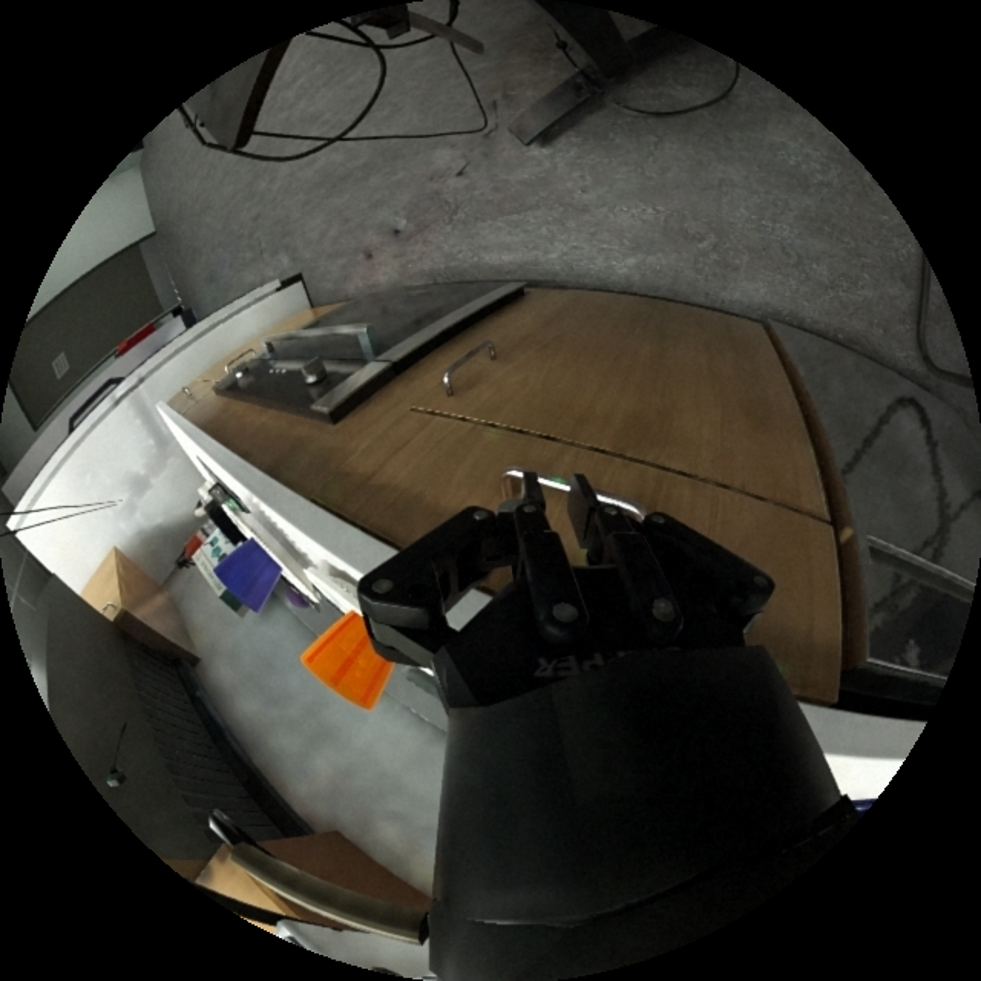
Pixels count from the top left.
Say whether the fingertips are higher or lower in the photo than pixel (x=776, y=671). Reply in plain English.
In the photo, the fingertips appear higher than pixel (x=776, y=671).
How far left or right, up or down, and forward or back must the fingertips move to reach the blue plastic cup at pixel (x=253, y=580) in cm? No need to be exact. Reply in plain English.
The hand-frame displacement from the fingertips to the blue plastic cup at pixel (x=253, y=580) is 30 cm to the left, 15 cm down and 8 cm forward.
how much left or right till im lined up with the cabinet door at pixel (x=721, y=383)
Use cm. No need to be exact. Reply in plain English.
The left-right offset of the cabinet door at pixel (x=721, y=383) with respect to the end effector is 25 cm to the right.
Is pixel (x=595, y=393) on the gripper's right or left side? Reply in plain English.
In the photo, pixel (x=595, y=393) is found to the right of the gripper.
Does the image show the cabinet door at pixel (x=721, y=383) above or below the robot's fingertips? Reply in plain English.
In the image, the cabinet door at pixel (x=721, y=383) is above the robot's fingertips.
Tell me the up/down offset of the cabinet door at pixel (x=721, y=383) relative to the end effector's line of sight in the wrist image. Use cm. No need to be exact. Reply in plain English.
In the wrist camera image, the vertical offset of the cabinet door at pixel (x=721, y=383) from the gripper's pointing line is 5 cm up.
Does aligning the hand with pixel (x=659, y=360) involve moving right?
Yes.
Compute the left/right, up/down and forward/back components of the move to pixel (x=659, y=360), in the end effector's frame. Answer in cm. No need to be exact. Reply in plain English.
The TCP reaches pixel (x=659, y=360) after a tool-frame translation of 19 cm to the right, 6 cm up and 28 cm forward.
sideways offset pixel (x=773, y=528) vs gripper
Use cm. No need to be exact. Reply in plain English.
To line the gripper up with pixel (x=773, y=528), it needs to move 18 cm to the right.
